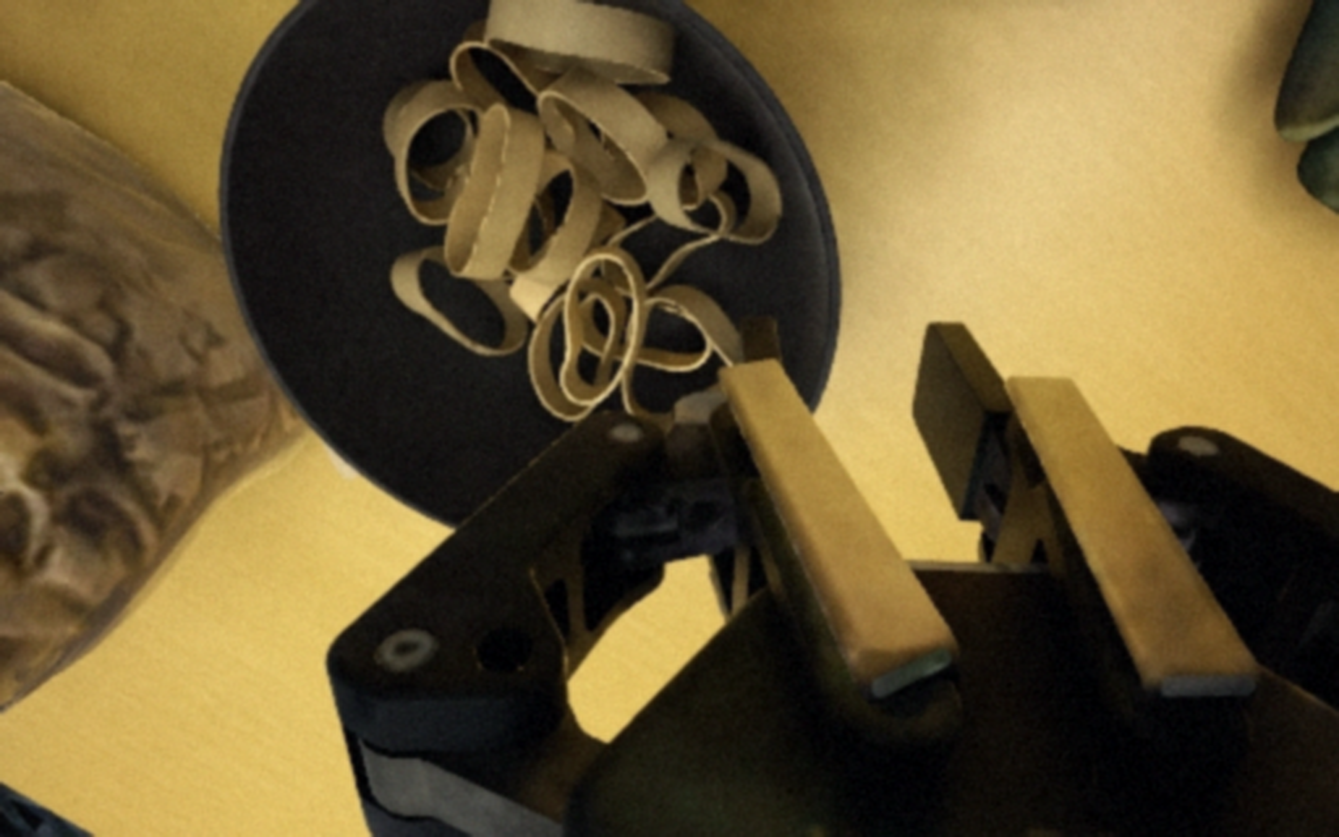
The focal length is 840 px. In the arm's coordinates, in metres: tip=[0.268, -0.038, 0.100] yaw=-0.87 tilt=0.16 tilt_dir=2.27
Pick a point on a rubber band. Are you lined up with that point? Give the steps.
Rubber band: pixel (574, 338)
Where the gripper would land: (848, 213)
Gap right in the picture ≈ -0.080 m
Gap up in the picture ≈ -0.034 m
Picture right, in the arm's axes = (cos(yaw), sin(yaw)) = (cos(-0.87), sin(-0.87)) = (0.645, -0.764)
Picture up, in the arm's axes = (-sin(yaw), cos(yaw)) = (0.764, 0.645)
Move = gap right × picture right + gap up × picture up = -0.080 × (0.645, -0.764) + (-0.034) × (0.764, 0.645) = (-0.078, 0.039) m
Target = tip + move = (0.268, -0.038) + (-0.078, 0.039) = (0.190, 0.001) m
Distance to move = √((-0.078)² + 0.039²) = 0.087 m
Lined up (within 0.02 m)? 0.087 ≥ 0.02, so no
